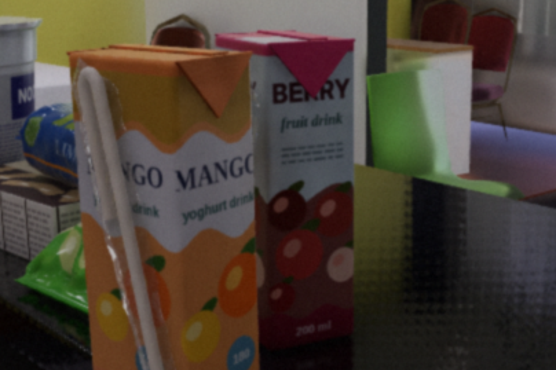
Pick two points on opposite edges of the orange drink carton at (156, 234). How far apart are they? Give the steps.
Real span ≈ 5.9 cm
Edge pixels: (82, 236), (254, 232)
Span in the image = √((254 - 82)² + (236 - 232)²) = 172 px
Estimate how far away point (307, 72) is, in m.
0.348
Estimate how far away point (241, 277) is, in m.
0.317
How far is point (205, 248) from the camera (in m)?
0.302
